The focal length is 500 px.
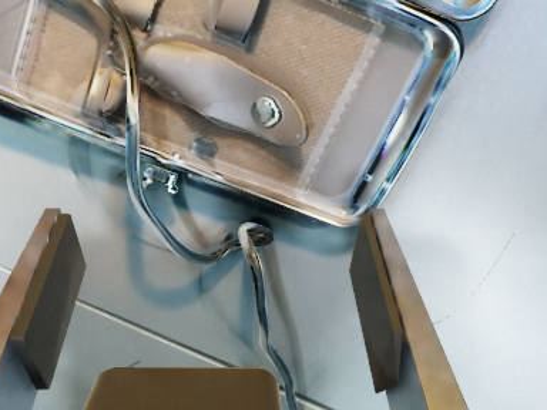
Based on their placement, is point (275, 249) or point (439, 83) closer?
point (439, 83)

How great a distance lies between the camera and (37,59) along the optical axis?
0.558ft

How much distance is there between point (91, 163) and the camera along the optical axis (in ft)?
0.630

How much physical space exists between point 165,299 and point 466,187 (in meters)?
0.136

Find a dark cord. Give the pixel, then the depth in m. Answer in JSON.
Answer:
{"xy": [113, 9], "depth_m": 0.157}

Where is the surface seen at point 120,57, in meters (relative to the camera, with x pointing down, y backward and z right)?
(-0.052, -0.172, -0.054)

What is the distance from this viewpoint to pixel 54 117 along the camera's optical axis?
17.0cm

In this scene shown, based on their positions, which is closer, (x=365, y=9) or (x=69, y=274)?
(x=69, y=274)

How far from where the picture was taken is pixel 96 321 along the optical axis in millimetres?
224

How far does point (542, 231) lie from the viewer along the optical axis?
219mm

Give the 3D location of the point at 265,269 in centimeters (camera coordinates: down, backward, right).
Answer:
(2.8, -21.8, -0.4)

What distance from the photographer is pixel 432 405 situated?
99 millimetres

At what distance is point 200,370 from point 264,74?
0.134 metres

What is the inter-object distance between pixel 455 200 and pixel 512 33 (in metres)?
0.065

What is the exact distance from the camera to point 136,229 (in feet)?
0.675

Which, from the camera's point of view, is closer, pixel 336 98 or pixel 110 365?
pixel 336 98

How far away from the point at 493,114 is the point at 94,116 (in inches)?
5.90

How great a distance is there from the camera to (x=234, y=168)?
192mm
